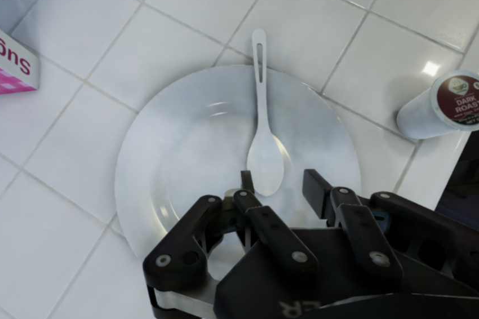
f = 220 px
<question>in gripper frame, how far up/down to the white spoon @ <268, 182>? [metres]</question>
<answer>Go 0.013 metres down.</answer>
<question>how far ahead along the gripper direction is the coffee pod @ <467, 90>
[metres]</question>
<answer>The coffee pod @ <467, 90>: 0.028 metres.</answer>
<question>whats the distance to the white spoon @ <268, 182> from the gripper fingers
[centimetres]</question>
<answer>2.6 centimetres in a straight line.</answer>
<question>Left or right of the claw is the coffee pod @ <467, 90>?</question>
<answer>My answer: right.</answer>
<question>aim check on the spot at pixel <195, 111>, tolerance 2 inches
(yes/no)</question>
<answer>No</answer>
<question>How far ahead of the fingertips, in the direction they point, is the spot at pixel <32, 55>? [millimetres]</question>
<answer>93 millimetres in the pointing direction.</answer>
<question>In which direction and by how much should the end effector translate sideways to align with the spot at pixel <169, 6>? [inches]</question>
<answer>Looks like 4.2 inches to the left.</answer>
